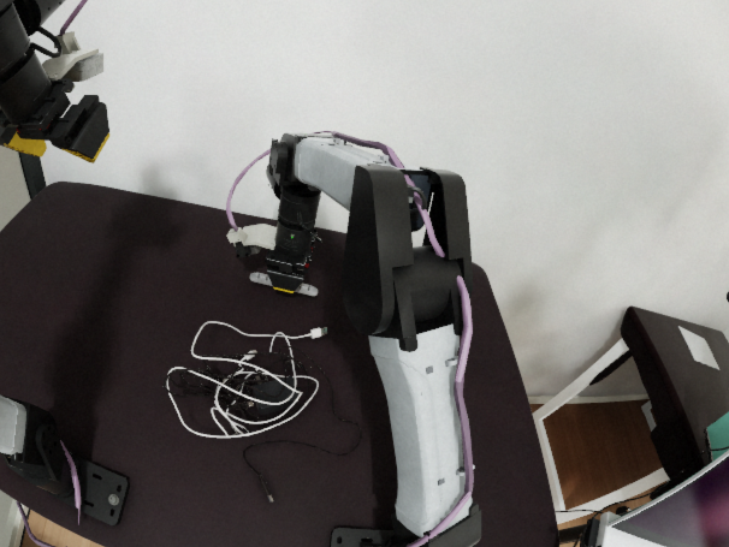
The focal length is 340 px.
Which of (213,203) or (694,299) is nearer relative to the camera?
(213,203)

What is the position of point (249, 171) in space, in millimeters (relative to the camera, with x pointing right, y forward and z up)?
(-247, 678, 220)

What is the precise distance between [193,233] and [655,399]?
140.3 centimetres

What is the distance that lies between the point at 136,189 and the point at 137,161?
8.1 centimetres

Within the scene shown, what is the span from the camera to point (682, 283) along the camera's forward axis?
915 millimetres

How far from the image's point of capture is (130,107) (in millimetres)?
550

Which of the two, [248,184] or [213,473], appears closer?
[213,473]

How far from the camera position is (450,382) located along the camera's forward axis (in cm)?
25.8

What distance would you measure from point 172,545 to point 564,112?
972 mm

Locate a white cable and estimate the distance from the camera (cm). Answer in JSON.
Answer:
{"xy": [314, 334], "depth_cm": 54.8}

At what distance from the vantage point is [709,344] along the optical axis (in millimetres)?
995

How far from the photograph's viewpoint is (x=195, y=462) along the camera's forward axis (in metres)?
0.35

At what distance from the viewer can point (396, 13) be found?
0.47 meters

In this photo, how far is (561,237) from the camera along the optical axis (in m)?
0.79

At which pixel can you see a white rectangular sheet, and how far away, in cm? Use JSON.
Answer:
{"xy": [703, 355], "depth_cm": 89.6}

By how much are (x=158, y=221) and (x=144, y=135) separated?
202 millimetres

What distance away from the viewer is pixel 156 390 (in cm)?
40.3

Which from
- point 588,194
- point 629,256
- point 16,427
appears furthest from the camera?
point 629,256

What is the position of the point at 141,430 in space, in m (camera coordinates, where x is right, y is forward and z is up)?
(-0.299, 0.353, -0.214)
